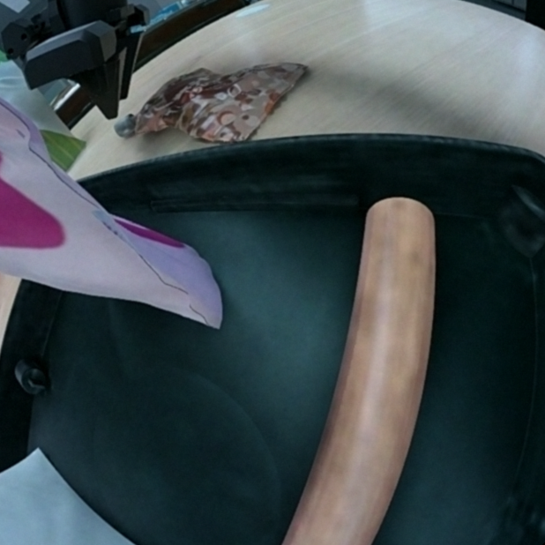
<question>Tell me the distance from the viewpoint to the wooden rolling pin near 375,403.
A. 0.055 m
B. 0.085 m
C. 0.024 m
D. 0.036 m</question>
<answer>A</answer>
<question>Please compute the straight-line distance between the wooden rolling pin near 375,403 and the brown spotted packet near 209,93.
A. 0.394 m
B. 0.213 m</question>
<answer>B</answer>
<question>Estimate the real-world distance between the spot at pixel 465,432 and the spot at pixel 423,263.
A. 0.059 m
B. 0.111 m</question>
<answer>A</answer>
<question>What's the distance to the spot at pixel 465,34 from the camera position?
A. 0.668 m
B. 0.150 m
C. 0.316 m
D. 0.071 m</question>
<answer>B</answer>
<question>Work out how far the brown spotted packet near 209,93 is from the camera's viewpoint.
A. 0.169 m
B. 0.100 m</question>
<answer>A</answer>
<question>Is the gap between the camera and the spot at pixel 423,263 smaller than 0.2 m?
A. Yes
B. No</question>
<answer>A</answer>
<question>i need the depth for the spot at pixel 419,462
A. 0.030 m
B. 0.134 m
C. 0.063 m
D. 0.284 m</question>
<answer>C</answer>
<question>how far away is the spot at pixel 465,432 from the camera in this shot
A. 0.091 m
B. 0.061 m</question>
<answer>B</answer>
